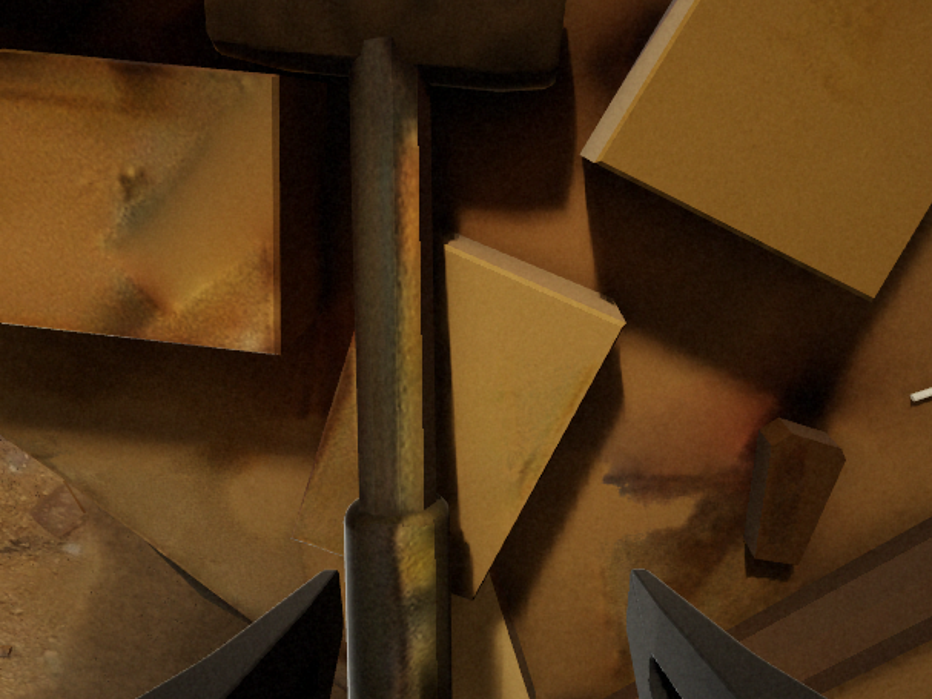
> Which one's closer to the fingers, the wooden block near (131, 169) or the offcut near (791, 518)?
The wooden block is nearest.
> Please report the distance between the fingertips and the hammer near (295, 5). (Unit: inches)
Estimated at 6.0 inches.
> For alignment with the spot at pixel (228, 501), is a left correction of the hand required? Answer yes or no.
yes
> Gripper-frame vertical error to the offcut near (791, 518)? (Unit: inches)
It's 2.2 inches down.
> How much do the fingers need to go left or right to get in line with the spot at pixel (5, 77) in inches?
Around 5.0 inches left.
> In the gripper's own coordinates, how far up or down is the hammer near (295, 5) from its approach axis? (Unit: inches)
Go 4.7 inches up.
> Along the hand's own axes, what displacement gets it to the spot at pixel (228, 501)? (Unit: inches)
Move the gripper 4.5 inches left, 2.5 inches down and 4.9 inches forward.
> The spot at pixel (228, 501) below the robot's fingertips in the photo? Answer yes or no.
No.
